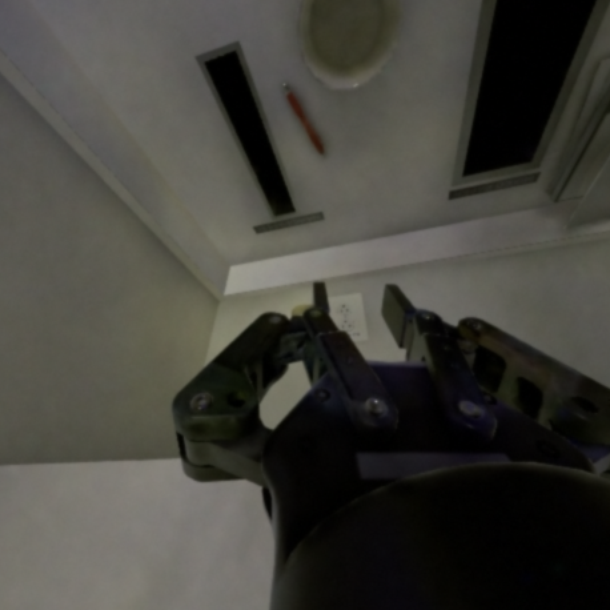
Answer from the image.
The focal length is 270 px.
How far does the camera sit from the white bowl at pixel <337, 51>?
It's roughly 330 mm from the lens.

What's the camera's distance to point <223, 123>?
Its depth is about 425 mm.

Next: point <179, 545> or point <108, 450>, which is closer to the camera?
Point <179, 545> is closer to the camera.

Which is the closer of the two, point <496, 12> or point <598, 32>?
Point <598, 32> is closest.

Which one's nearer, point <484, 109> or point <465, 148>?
The nearer one is point <465, 148>.

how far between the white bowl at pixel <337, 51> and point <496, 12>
The distance is about 615 mm.

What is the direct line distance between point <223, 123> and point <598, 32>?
Looks like 572 mm.

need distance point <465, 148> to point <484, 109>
About 428 mm, straight-line.

